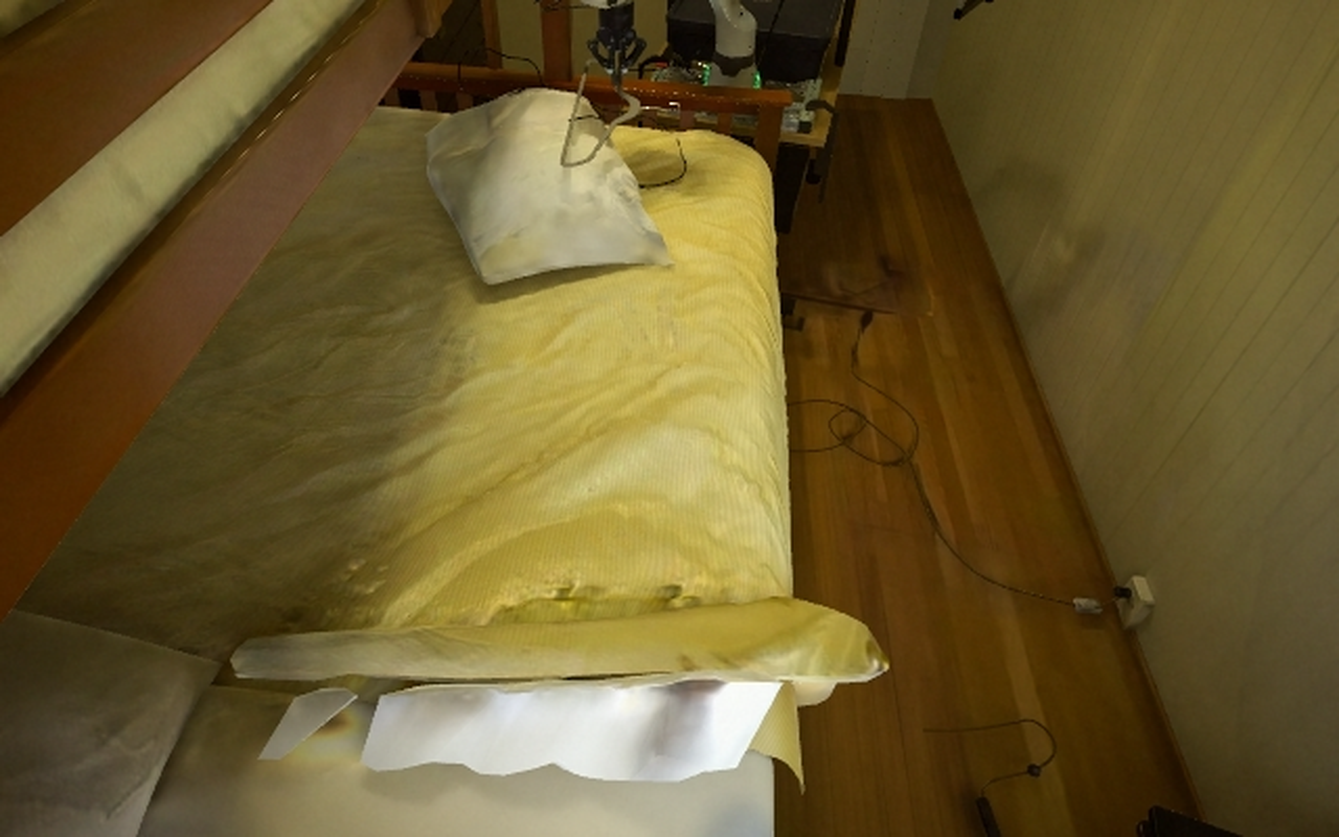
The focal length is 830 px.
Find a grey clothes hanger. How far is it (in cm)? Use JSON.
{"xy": [630, 114], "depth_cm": 174.9}
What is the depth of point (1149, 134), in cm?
219.1
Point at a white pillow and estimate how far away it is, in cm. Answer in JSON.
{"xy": [599, 220], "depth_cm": 167.7}
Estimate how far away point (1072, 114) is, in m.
2.651
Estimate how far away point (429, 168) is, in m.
1.839
